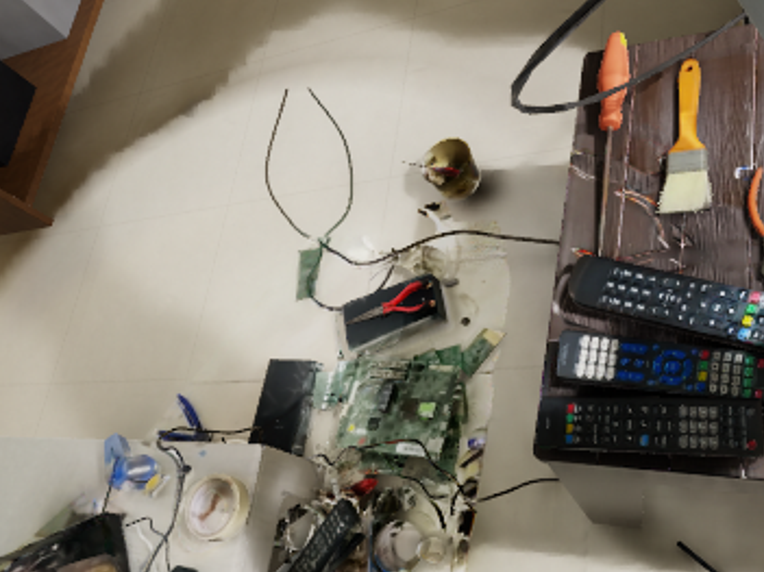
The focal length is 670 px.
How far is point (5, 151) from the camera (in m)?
1.68
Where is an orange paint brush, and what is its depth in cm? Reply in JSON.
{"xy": [686, 157], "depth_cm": 62.5}
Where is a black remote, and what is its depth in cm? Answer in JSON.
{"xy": [312, 557], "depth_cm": 96.1}
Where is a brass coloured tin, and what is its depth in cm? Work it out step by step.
Position in the image: (466, 183)
Edges: (431, 146), (474, 190)
Size in the image = √((474 − 431)² + (190 − 146)²) = 62 px
Real size ≈ 10.6 cm
Depth = focal length × real size ÷ size in the image = 670 × 10.6 ÷ 62 = 114.5 cm
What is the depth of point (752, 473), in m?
0.52
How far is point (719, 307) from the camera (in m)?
0.55
